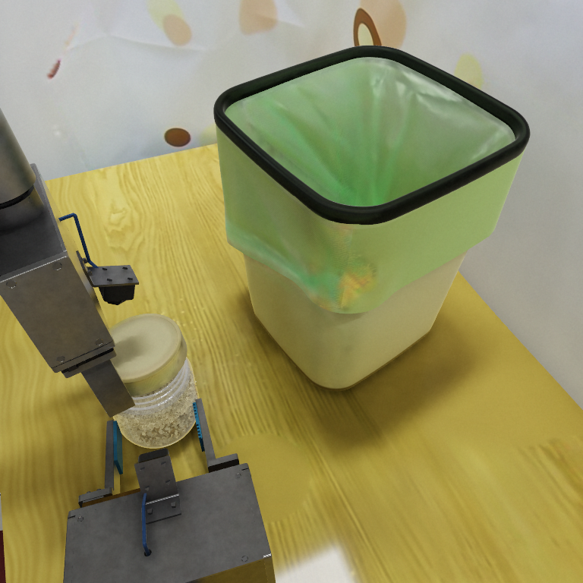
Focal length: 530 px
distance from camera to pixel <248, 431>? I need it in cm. 54.6 cm.
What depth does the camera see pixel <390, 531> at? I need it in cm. 47.8 cm.
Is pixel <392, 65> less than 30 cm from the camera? No.
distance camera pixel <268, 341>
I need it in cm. 62.6 cm.
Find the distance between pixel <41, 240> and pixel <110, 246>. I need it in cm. 42.2 cm.
